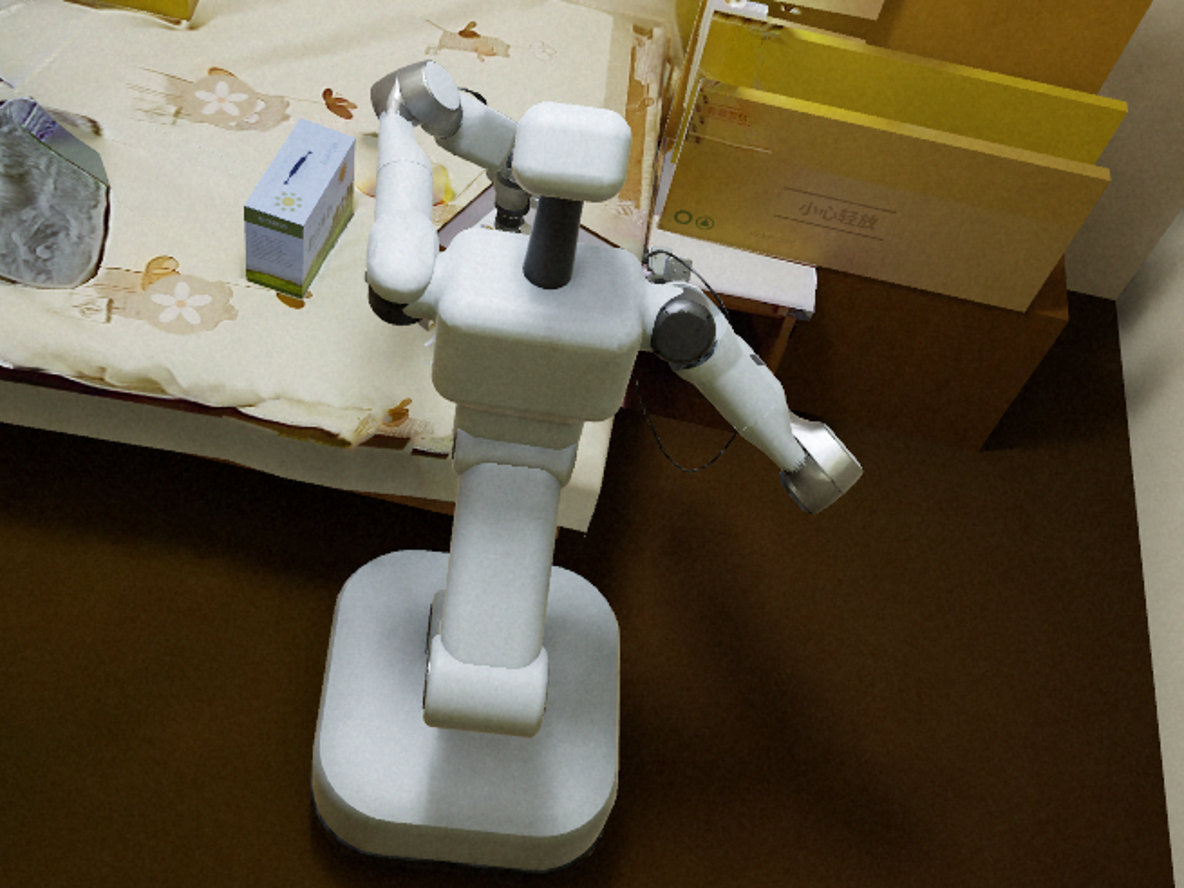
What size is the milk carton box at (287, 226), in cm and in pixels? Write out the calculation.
Actual size ≈ 34.5 cm
Edges: (255, 283), (341, 133)
Size in the image = sqrt((341 - 255)^2 + (283 - 133)^2) = 173 px
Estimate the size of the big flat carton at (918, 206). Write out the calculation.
Actual size ≈ 83.2 cm
Edges: (679, 153), (1071, 241)
Size in the image = sqrt((1071 - 679)^2 + (241 - 153)^2) = 402 px
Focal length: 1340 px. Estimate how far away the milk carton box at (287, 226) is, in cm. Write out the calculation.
Depth = focal length * actual size / size in the image = 1340 * 34.5 / 173 = 267.2 cm
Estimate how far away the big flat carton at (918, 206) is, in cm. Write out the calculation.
Depth = focal length * actual size / size in the image = 1340 * 83.2 / 402 = 277.3 cm
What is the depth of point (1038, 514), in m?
3.281
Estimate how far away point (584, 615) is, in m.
2.681
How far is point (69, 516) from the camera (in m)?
2.978
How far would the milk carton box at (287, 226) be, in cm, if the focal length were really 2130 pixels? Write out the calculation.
Depth = focal length * actual size / size in the image = 2130 * 34.5 / 173 = 424.8 cm
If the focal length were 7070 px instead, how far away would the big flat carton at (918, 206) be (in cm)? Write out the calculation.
Depth = focal length * actual size / size in the image = 7070 * 83.2 / 402 = 1463.2 cm
